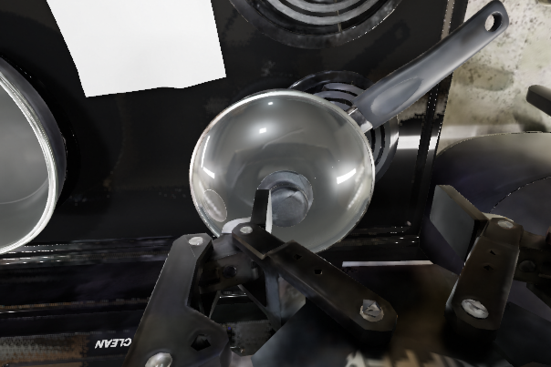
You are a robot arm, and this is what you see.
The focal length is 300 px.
Tell me the sideways distance I'd have to cover to line up with the pot near (x=374, y=114). No need to be exact. Spell it out.
Answer: Right: five centimetres.
Find the offset of point (x=35, y=84) from the fingertip point, expressed in the gripper frame. No need to be exact. Spell it out.
Answer: Left: thirty-two centimetres, then up: four centimetres, then forward: twenty-one centimetres.
Determine whether point (x=434, y=17) is within 68 centimetres of the end-effector fingertips.
Answer: Yep.
For alignment with point (x=392, y=144), would you move the gripper left or right?
Answer: Right.
